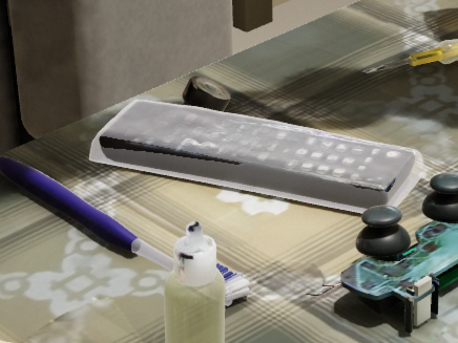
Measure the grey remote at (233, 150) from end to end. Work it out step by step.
True size ≈ 17.4 cm
Opposite edges: (105, 125), (414, 185)
Size in the image = √((414 - 105)² + (185 - 125)²) = 315 px
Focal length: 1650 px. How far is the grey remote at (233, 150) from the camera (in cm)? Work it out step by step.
Depth = focal length × true size / size in the image = 1650 × 17.4 / 315 = 91.1 cm
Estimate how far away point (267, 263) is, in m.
0.827
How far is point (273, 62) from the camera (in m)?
1.013
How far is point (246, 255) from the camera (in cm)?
83.4
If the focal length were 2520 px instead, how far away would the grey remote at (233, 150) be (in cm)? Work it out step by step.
Depth = focal length × true size / size in the image = 2520 × 17.4 / 315 = 139.2 cm
